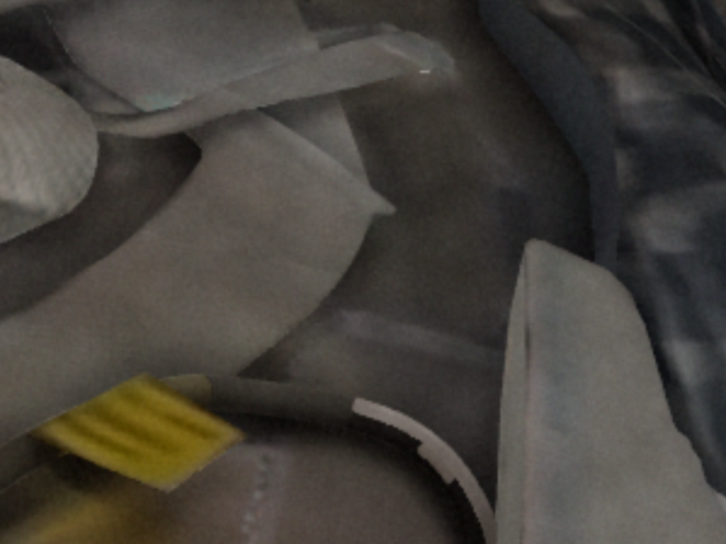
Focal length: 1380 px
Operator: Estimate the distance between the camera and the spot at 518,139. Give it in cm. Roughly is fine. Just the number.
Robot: 41
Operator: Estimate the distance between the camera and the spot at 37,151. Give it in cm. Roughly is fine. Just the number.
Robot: 33
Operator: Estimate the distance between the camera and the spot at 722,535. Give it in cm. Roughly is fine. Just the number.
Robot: 31
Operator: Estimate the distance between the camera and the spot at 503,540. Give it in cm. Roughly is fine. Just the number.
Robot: 29
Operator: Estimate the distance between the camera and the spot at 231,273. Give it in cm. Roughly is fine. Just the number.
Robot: 33
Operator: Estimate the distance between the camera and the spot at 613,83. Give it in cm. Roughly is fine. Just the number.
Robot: 40
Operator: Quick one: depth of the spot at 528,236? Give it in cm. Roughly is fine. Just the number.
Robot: 39
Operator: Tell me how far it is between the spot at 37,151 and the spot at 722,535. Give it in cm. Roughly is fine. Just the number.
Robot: 18
